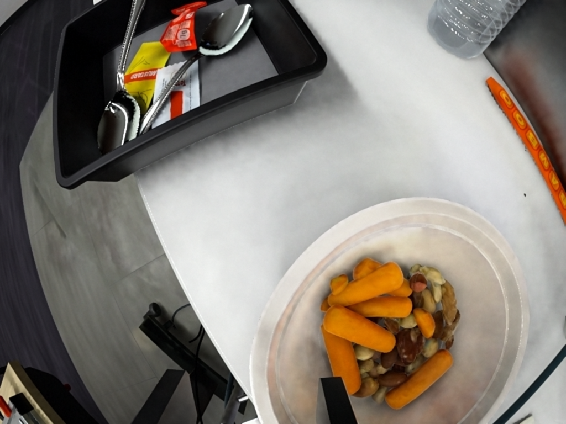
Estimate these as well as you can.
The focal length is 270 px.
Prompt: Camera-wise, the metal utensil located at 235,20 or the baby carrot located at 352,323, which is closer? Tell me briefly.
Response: The baby carrot is in front.

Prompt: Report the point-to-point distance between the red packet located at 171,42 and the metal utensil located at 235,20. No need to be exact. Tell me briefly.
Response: Around 6 cm, point to point.

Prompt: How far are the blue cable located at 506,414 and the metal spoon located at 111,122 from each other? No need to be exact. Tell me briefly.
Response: I'd say 38 cm.

